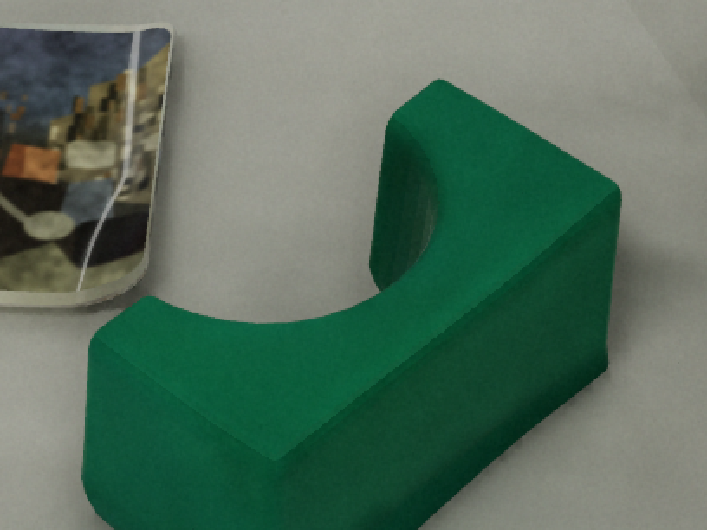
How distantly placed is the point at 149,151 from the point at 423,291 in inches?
2.65

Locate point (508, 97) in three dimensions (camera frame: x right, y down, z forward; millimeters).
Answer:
(21, -22, 466)

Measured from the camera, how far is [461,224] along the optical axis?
0.404m

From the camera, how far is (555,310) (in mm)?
411

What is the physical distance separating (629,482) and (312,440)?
5.2 cm

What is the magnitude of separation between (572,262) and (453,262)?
0.053 ft

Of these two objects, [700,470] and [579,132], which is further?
[579,132]

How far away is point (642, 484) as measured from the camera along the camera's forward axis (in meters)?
0.416

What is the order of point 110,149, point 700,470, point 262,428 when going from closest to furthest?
point 262,428 → point 700,470 → point 110,149

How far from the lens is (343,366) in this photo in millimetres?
388

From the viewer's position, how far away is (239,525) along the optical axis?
38.8 cm

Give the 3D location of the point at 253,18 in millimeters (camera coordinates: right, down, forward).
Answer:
(-14, -34, 477)

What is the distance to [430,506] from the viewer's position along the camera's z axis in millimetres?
410

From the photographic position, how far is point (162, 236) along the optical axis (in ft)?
1.462

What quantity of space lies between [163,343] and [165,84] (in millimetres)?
77

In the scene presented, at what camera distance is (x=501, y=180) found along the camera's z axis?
409 mm

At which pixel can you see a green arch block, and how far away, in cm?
(316, 406), 38.3 cm
